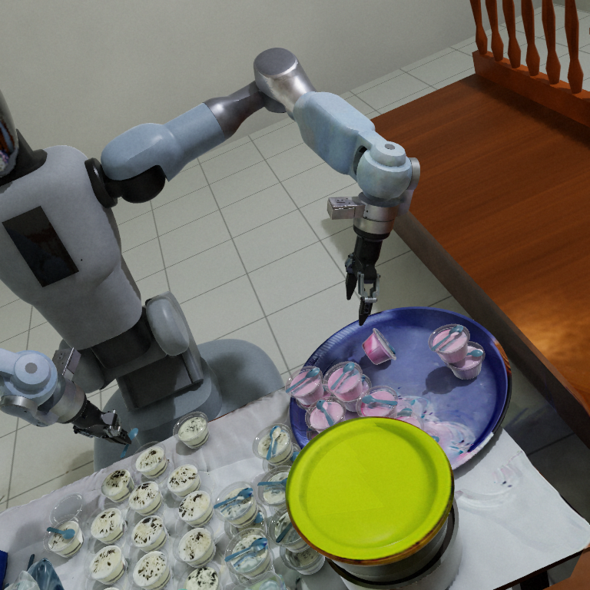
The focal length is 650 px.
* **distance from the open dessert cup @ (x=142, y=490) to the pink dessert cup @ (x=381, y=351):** 0.56 meters.
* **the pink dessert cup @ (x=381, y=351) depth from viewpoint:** 1.34 meters.
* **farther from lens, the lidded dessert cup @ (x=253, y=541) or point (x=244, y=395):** Point (x=244, y=395).
